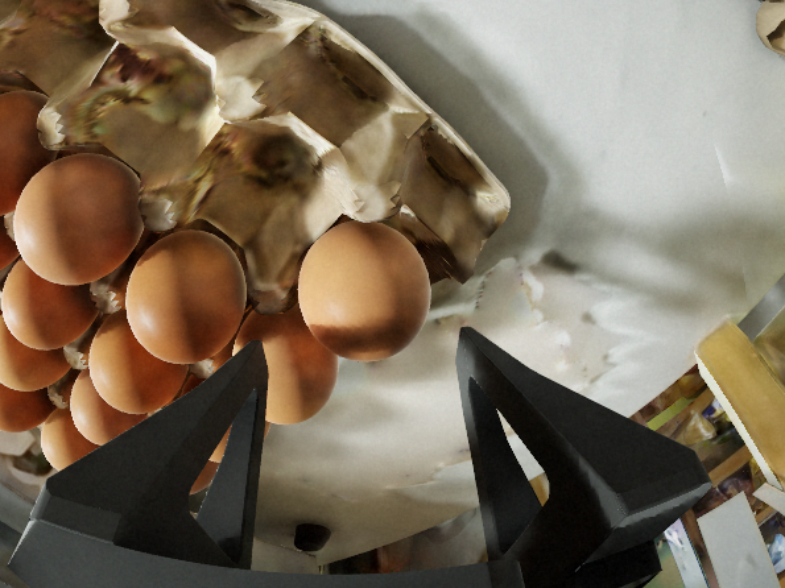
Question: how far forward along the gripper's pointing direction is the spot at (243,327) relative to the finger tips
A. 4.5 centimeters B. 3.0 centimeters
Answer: B.

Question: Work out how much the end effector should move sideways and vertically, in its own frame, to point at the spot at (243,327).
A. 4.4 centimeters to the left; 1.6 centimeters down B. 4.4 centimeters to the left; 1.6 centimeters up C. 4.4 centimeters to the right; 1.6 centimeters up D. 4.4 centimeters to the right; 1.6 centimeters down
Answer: A.

